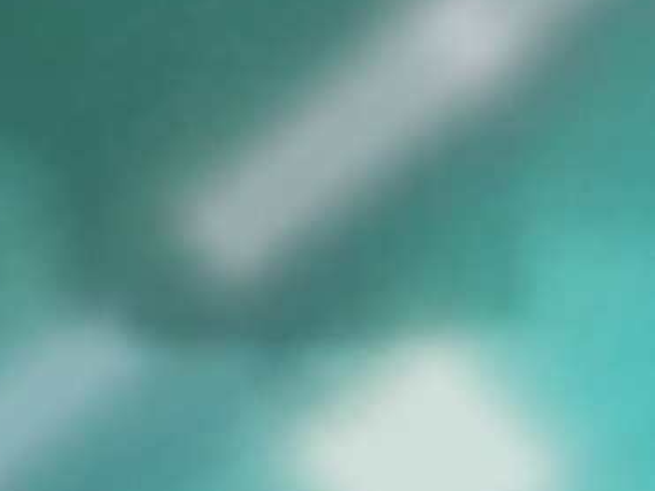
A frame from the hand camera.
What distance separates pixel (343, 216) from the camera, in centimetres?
Approximately 18 cm.
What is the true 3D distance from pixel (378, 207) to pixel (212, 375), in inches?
Around 2 in, point to point.
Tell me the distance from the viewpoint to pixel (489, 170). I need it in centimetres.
Roughly 18 cm.
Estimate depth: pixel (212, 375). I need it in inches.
Its depth is about 7 in.
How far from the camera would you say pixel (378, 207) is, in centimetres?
I'd estimate 18 cm.
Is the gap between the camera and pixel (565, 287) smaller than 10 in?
Yep
